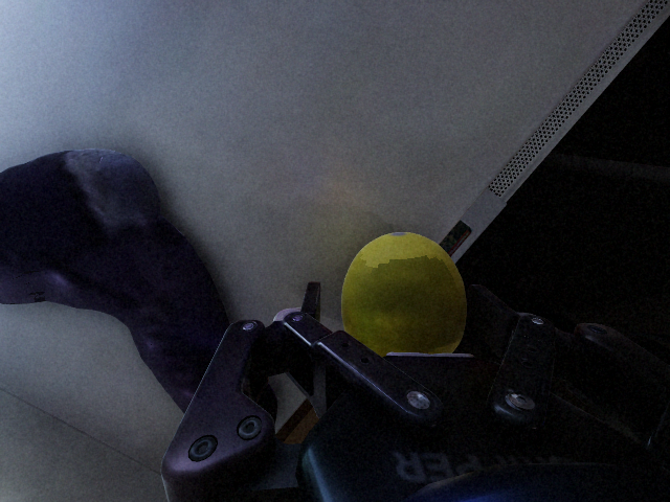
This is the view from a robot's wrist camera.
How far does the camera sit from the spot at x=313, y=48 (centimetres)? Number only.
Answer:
14.7
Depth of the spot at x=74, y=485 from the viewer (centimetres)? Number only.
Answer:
19.9
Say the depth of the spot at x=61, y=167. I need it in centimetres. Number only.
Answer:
13.9
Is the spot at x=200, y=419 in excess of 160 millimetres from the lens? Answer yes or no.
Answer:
no
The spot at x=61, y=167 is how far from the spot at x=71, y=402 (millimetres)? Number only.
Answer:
196
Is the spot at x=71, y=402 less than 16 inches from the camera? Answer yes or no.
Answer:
yes
